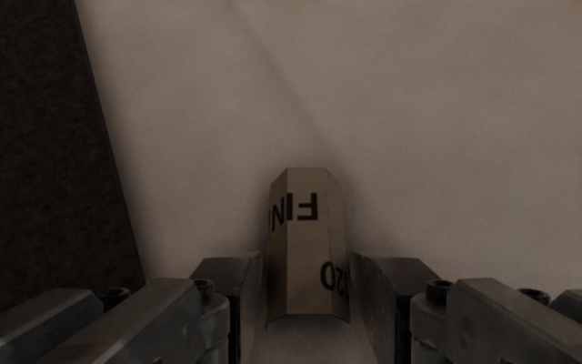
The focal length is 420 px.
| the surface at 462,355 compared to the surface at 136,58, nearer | The surface at 462,355. |
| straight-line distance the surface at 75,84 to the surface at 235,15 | 79 millimeters. |
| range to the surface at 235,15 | 199 millimeters. |
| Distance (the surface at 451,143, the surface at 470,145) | 7 millimeters. |
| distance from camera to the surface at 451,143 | 163 millimeters. |
